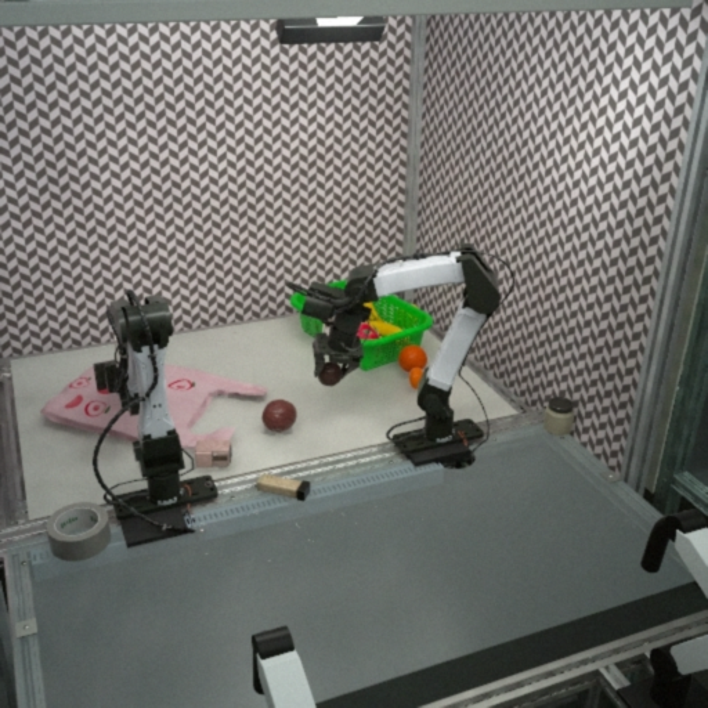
Looking through the camera, the beige jar seen at (553,425) is about 1.94 m away.
The nearer to the camera, of the beige bottle seen at (277,484) and the orange fake orange seen at (405,360), is the beige bottle.
The range from the camera to the pink small box seen at (208,454) is 1.80 m.
Measured in 3D, the distance from the orange fake orange seen at (405,360) to the dark reddish-brown fruit seen at (282,418) is 0.41 m.
Ranking pixel (223,311) and the dark reddish-brown fruit seen at (282,418) by depth, the farther comes out as pixel (223,311).
Of pixel (140,198) and pixel (421,296), the camera is closer to pixel (140,198).
Looking through the camera, pixel (309,137) is about 2.33 m away.
